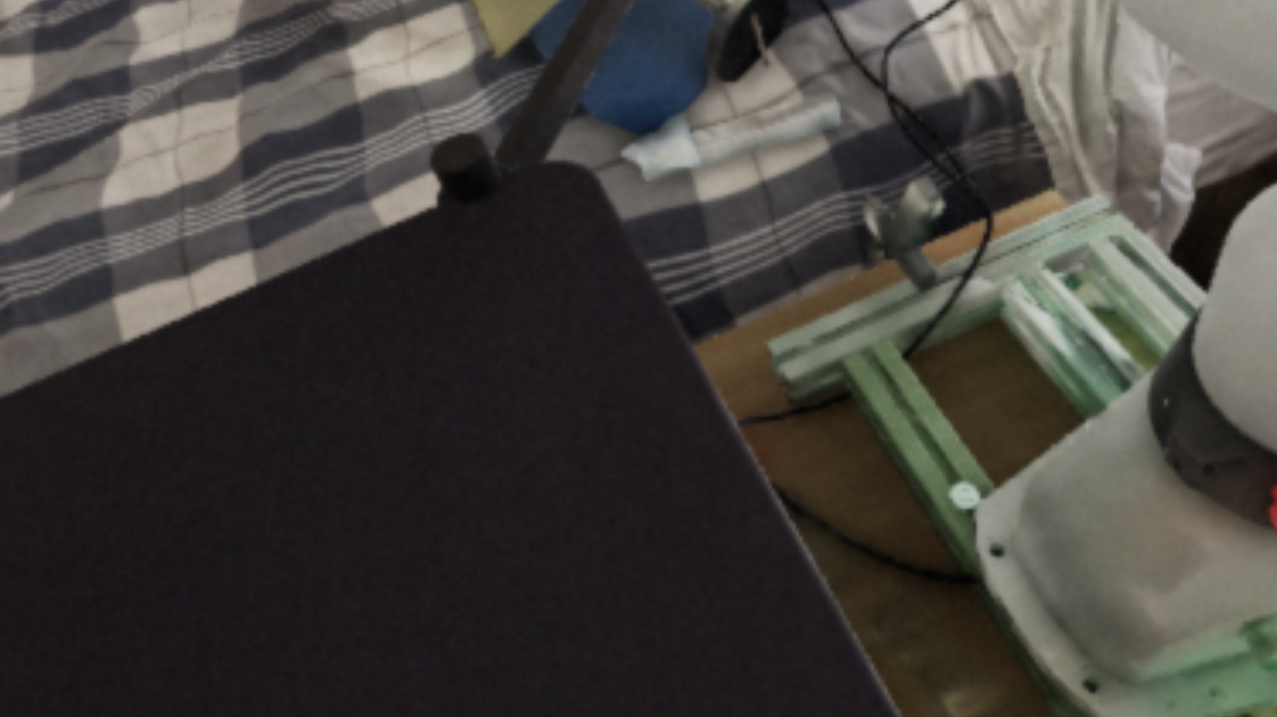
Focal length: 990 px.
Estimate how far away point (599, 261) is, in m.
0.487
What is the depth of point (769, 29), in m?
1.049
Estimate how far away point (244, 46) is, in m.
1.292
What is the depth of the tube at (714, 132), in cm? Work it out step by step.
Real size: about 22.1 cm
Opposite edges: (628, 157), (836, 99)
Size in the image = sqrt((836 - 628)^2 + (157 - 99)^2) = 216 px
Distance from the camera = focal length * real size / size in the image = 990 * 22.1 / 216 = 101.3 cm
